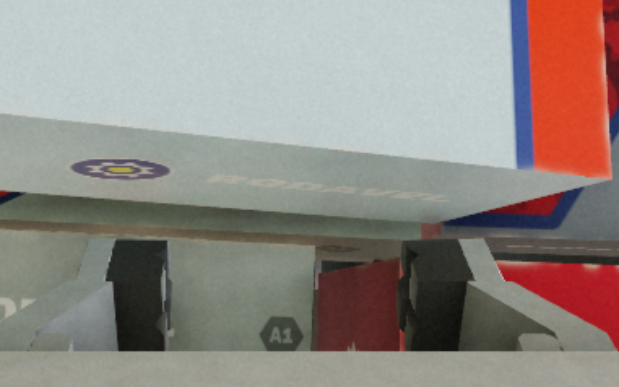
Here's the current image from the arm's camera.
Judge whether the point at (52, 34) lies more than 16cm away from the camera.
Answer:
no
If you measured from the camera, would the point at (166, 270) or the point at (379, 340) be closer? Use a full sentence.
Answer:
Of the two, the point at (166, 270) and the point at (379, 340), the one nearest the camera is the point at (166, 270).
Along the viewing direction, how far away is the point at (478, 176)? Use a full sentence.
Answer:
Judging by eye, the point at (478, 176) is 17.1cm from the camera.
I'm trying to figure out how much farther back the point at (176, 285) is than the point at (406, 75). Any idea? Use a full sentence.
Answer:
The depth of the point at (176, 285) minus the depth of the point at (406, 75) comes out to 5.7cm.
distance from camera to the point at (30, 283)? Use a full sentence.
Answer:
The range from the camera to the point at (30, 283) is 21.3cm.
Distance between the point at (30, 283) and the point at (478, 176) please
Use a full sentence.
Answer:
Going straight from the point at (30, 283) to the point at (478, 176) covers 10.9cm.
Estimate, in the real 3D scene, the distance from the point at (379, 340) to the point at (52, 34). Use a full sentence.
Answer:
The distance from the point at (379, 340) to the point at (52, 34) is 10.5cm.
